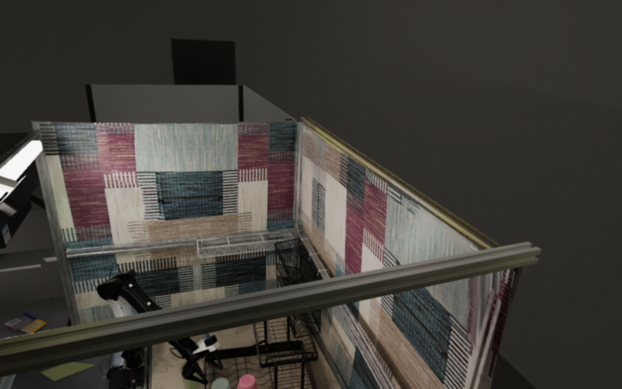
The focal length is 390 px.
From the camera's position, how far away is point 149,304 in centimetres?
141.2

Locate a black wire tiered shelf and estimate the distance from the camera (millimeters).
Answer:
(306,264), 1767 millimeters

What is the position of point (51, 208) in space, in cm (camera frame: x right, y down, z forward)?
(-100.6, 5.5, 153.4)

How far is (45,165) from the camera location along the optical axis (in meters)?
1.474

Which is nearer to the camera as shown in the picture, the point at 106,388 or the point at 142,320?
the point at 142,320

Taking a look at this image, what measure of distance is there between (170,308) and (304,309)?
178 mm

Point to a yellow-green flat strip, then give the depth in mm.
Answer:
(71, 368), 1579 mm

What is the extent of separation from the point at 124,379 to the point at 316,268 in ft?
2.801

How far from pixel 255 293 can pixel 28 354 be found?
264 mm

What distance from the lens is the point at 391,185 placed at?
3.597ft

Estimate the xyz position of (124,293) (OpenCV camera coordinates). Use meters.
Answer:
(-0.669, 0.356, 1.414)

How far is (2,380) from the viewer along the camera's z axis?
1521 mm

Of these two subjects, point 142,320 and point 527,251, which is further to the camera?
point 527,251

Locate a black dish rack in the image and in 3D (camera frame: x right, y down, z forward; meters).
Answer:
(275, 348), at (-0.151, 0.653, 1.674)

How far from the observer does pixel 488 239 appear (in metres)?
0.805

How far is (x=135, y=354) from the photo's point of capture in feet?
4.948

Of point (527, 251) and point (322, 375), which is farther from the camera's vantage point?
point (322, 375)

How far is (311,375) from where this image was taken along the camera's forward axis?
1533mm

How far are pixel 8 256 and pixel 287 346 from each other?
1227mm

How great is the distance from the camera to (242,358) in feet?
5.494
